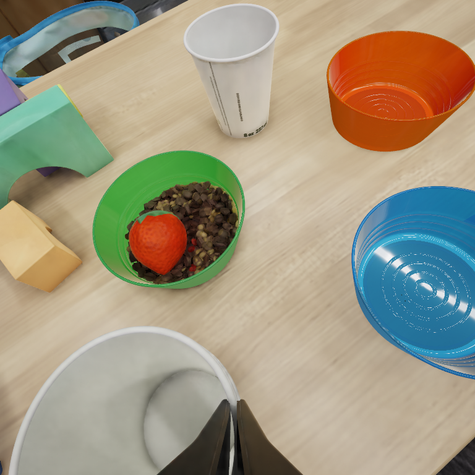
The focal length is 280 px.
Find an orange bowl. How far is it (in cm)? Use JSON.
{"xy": [397, 72], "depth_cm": 29.4}
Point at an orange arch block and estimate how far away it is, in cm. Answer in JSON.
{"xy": [28, 247], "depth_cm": 23.3}
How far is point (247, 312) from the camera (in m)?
0.223
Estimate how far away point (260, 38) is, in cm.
26.3
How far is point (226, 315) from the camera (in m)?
0.224
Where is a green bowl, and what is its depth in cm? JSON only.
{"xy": [113, 225], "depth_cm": 23.9}
